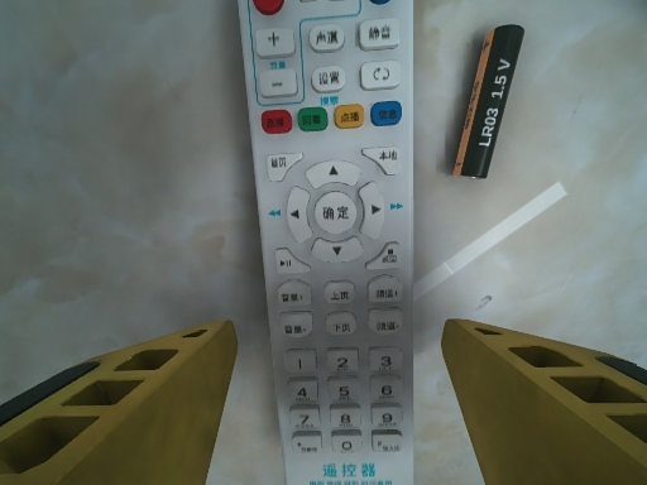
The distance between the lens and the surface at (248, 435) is 122 mm.
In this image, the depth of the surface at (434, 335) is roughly 108 mm.
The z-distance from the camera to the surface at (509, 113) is 89 mm.
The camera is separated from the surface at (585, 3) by 82 mm.
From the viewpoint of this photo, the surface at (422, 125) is 91 mm away.
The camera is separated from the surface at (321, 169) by 76 mm.
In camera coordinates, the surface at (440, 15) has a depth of 84 mm.
